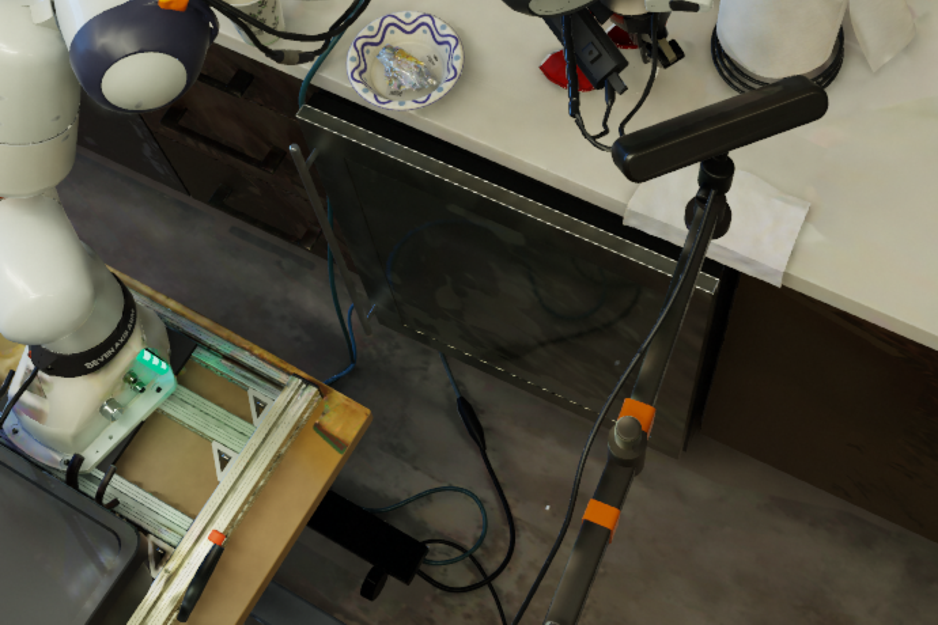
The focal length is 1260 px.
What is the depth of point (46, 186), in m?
1.164
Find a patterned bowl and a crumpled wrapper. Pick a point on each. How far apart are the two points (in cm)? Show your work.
Patterned bowl: at (431, 36), depth ~ 164.1 cm
Crumpled wrapper: at (415, 78), depth ~ 160.4 cm
Gap across the image ~ 6.2 cm
Depth gap = 164.1 - 160.4 = 3.7 cm
Total distance = sqrt(gap across the image**2 + depth gap**2) = sqrt(6.2**2 + 3.7**2) = 7.2 cm
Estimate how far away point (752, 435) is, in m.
2.077
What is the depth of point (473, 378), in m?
2.367
